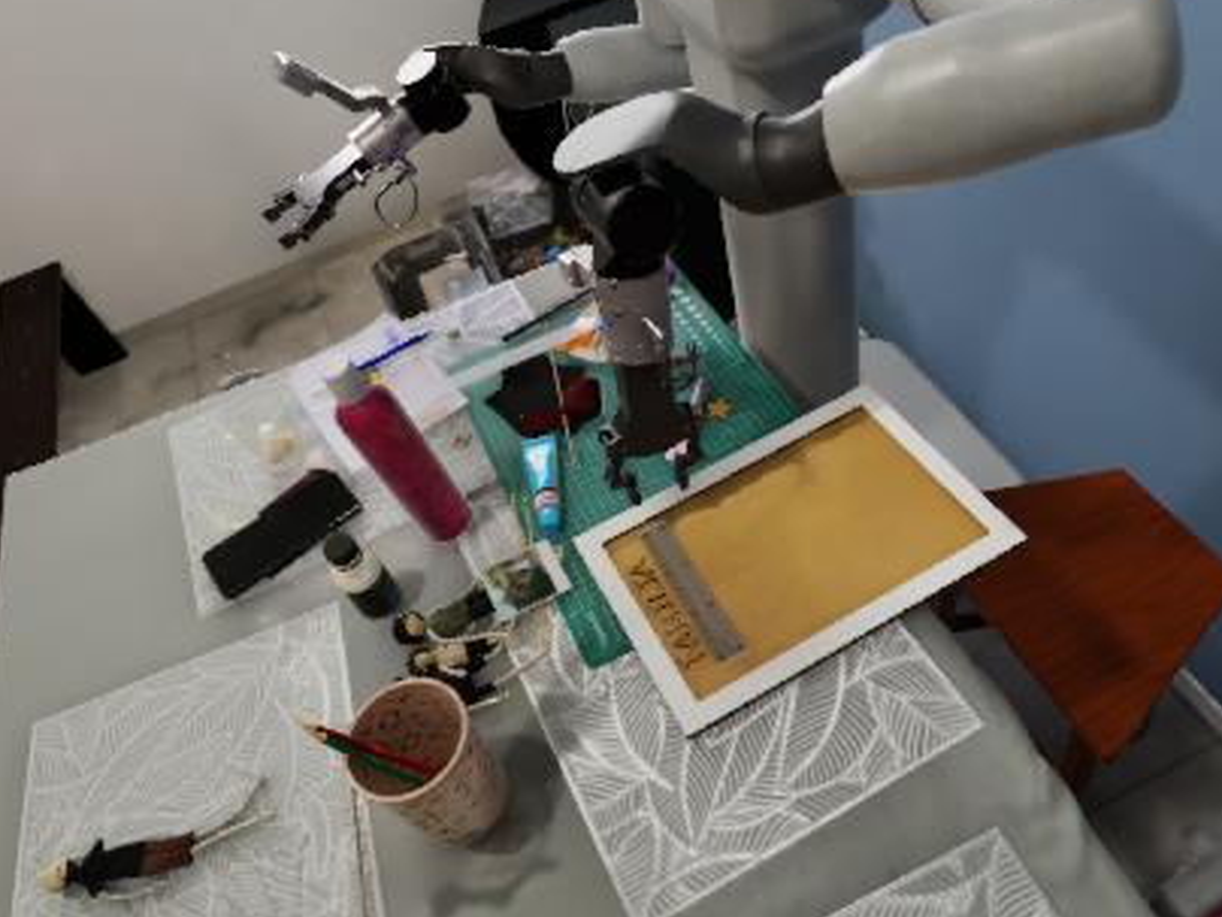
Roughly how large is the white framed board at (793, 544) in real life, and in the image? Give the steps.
Physical size: about 33.6 cm
Opposite edges: (629, 640), (943, 458)
Size in the image = sqrt((943 - 629)^2 + (640 - 458)^2) = 363 px
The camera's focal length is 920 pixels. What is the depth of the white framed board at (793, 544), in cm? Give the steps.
Distance from the camera = focal length * physical size / size in the image = 920 * 33.6 / 363 = 85.2 cm
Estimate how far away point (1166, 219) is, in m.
1.095
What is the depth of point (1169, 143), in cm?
104.2
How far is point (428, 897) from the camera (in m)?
0.706
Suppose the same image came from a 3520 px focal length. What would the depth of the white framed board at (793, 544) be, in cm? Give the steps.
Distance from the camera = focal length * physical size / size in the image = 3520 * 33.6 / 363 = 325.8 cm
